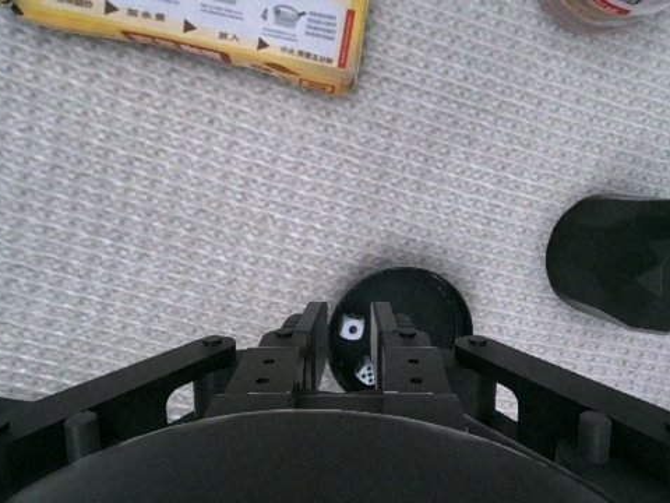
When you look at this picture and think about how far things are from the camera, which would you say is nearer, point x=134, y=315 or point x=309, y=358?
Point x=309, y=358.
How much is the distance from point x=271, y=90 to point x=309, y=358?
14.7 centimetres.
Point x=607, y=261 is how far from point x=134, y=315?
24.1 centimetres.
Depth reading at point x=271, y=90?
21.3 centimetres.
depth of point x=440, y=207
23.1 centimetres.
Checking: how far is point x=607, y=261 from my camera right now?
19.6 centimetres.
